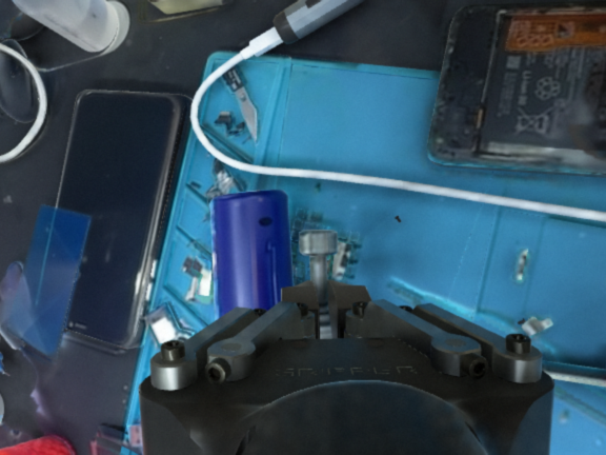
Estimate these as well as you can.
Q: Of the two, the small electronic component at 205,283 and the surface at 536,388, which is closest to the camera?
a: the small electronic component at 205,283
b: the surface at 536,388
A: b
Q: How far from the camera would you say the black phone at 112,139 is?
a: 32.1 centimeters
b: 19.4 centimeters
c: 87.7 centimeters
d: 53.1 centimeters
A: a
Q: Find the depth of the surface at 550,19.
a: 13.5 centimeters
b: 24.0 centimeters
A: b
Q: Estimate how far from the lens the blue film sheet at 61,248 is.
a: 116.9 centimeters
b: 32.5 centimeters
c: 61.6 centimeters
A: b
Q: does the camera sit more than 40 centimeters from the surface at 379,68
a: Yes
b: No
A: b
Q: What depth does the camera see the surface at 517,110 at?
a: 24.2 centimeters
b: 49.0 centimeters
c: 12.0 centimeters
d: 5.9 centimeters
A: a
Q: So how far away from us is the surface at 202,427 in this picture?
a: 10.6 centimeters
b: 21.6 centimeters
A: a
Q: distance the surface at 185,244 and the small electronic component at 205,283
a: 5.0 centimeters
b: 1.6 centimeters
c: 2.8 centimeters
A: c
